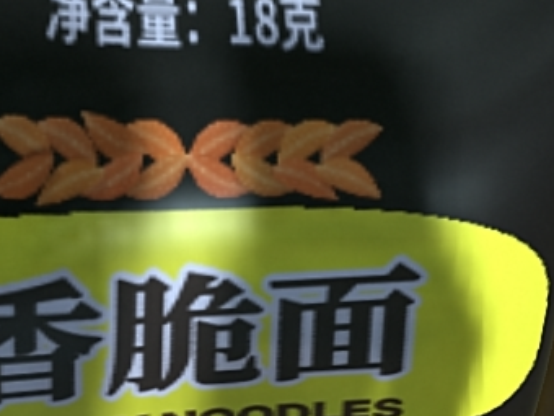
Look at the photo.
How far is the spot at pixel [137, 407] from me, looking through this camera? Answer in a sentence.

The depth is 0.124 metres.

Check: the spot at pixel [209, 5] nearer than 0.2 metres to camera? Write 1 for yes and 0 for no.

1

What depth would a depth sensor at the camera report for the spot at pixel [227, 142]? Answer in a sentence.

Its depth is about 0.119 metres.

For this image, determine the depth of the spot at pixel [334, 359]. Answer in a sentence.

It's roughly 0.128 metres from the lens.

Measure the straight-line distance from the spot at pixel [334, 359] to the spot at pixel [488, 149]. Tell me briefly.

~0.026 metres

